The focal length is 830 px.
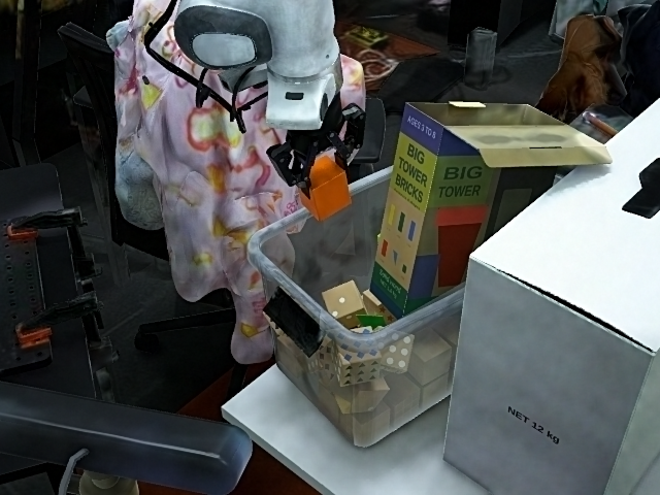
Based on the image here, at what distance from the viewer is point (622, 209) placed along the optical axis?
3.338 feet

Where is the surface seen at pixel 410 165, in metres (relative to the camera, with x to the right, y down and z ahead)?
(0.112, -0.114, 1.141)

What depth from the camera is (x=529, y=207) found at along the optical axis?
3.425ft

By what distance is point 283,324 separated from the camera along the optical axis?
45.23 inches

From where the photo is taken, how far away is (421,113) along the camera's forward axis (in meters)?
1.109

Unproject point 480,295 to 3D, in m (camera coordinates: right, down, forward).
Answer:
(0.181, 0.058, 0.991)

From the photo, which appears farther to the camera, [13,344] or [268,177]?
[268,177]

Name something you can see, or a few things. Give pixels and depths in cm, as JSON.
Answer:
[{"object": "orange toy block", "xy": [327, 191], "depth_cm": 112.3}, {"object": "blue-grey cloth", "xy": [136, 187], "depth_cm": 137.1}]

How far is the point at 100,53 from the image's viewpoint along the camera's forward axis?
1439 millimetres

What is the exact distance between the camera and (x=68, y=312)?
3.467 feet

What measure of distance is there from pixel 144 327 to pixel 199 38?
4.884 ft

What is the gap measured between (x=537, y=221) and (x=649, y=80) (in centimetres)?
128.1

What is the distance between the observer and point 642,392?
0.892m

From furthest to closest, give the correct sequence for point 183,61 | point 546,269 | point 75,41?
point 75,41
point 183,61
point 546,269

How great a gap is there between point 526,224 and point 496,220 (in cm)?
17.0

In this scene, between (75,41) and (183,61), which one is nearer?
(183,61)

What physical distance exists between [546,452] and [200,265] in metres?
0.637

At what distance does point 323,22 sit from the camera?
906mm
